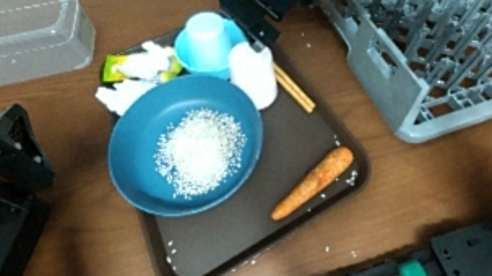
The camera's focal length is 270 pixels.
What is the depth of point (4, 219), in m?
0.219
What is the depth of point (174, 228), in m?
0.344
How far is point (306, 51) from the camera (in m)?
0.495
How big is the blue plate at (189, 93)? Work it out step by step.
Physical size: about 20.4 cm
Opposite edges: (129, 201), (241, 88)
Apparent size = sqrt((241 - 129)^2 + (201 - 88)^2) = 159 px
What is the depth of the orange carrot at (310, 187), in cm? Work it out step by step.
Physical size: about 12.3 cm
Opposite edges: (281, 217), (348, 149)
Apparent size = sqrt((348 - 281)^2 + (217 - 149)^2) = 95 px
Depth = focal length * physical size / apparent size = 270 * 12.3 / 95 = 35.0 cm
